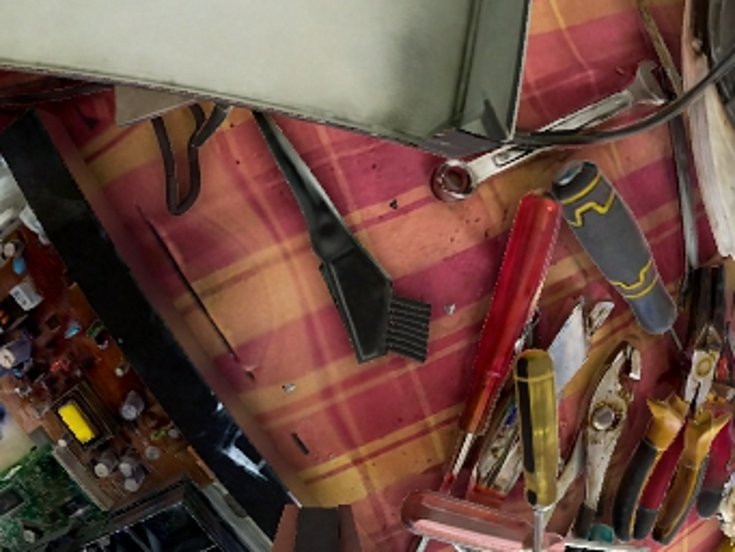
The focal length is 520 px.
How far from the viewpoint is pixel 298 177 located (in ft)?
0.80

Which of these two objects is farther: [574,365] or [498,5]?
[574,365]

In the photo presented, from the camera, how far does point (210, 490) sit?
254mm

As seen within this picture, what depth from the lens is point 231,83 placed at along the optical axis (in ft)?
0.42

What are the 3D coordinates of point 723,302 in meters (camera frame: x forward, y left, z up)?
(0.296, -0.242, -0.018)

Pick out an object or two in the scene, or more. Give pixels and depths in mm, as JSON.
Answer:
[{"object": "slip joint pliers", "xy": [598, 440], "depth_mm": 289}, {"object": "red screwdriver", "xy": [518, 311], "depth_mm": 255}]

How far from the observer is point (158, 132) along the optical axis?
215 millimetres

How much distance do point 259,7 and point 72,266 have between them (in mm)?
143

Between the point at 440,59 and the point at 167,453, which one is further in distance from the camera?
the point at 167,453

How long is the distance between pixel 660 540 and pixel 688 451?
0.244 feet

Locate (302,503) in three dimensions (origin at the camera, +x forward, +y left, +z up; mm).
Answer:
(237, 30, -112)

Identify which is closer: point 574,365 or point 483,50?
point 483,50

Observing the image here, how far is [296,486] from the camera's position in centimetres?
24.7

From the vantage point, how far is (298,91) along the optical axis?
0.13m

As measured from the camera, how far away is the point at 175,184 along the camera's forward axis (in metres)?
0.23

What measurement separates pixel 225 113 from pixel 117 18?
0.221 feet

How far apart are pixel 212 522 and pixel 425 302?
150mm

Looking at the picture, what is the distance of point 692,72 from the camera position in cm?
24.0
